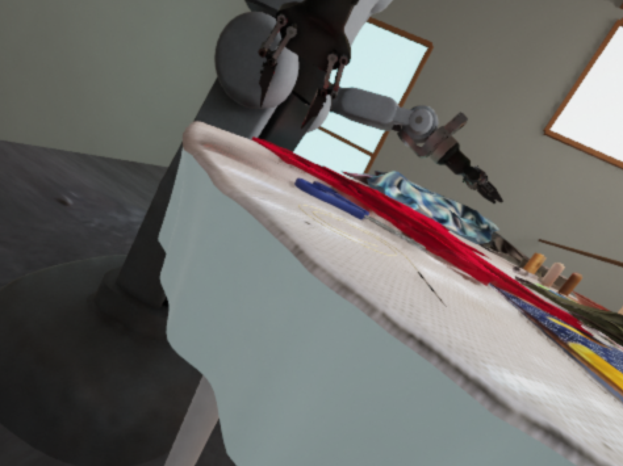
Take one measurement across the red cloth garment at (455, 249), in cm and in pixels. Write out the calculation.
Physical size ≈ 40.4 cm
Edge pixels: (307, 158), (594, 335)
Size in pixels = √((594 − 307)² + (335 − 158)²) = 337 px
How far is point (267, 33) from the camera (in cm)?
47.7
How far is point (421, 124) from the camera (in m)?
0.77
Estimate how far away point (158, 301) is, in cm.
67.6
